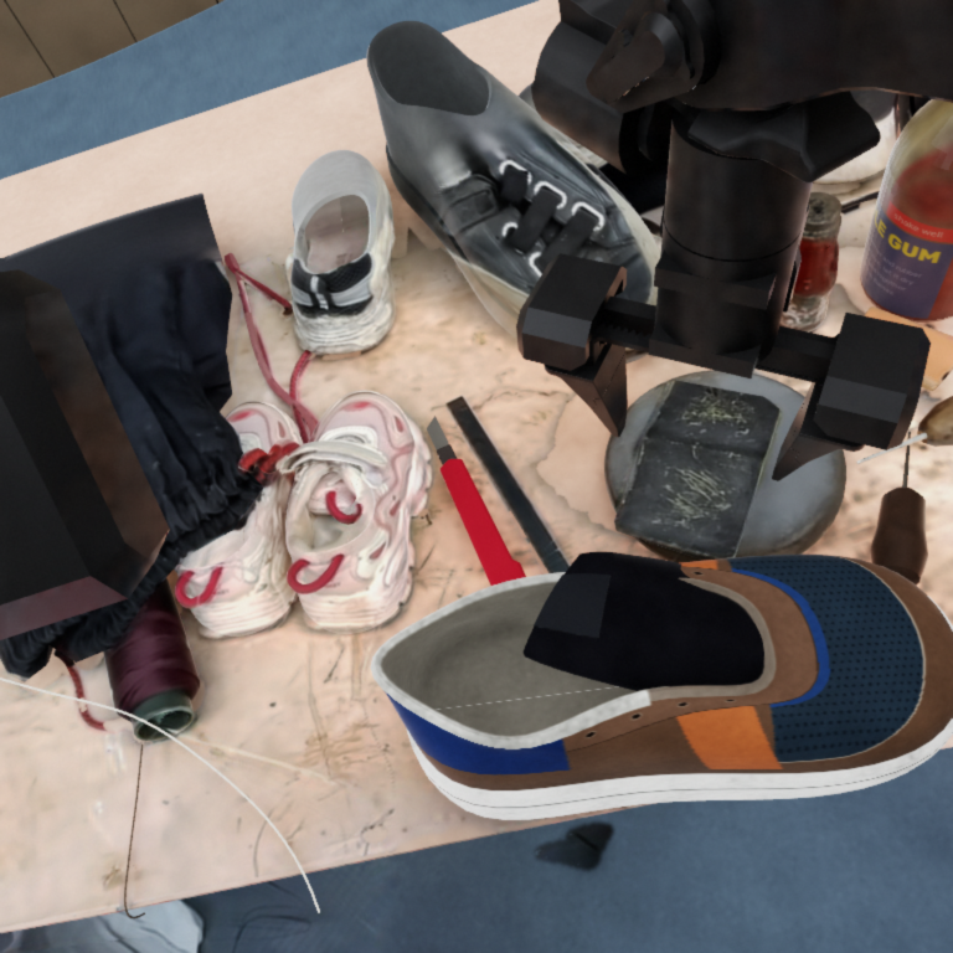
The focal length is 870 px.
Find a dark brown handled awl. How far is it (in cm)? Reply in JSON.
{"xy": [908, 530], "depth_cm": 45.3}
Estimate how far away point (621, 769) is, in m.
0.39
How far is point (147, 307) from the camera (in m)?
0.55
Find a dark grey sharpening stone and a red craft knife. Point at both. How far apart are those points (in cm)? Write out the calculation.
Dark grey sharpening stone: at (716, 464), depth ≈ 49.9 cm
Red craft knife: at (489, 539), depth ≈ 51.1 cm
Offset across the image ≈ 13.6 cm
Depth offset = 51.1 - 49.9 = 1.2 cm
Total distance = √(offset across the image² + depth offset²) = √(13.6² + 1.2²) = 13.7 cm
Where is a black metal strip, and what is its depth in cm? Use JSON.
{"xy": [532, 523], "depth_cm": 52.1}
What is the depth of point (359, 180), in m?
0.62
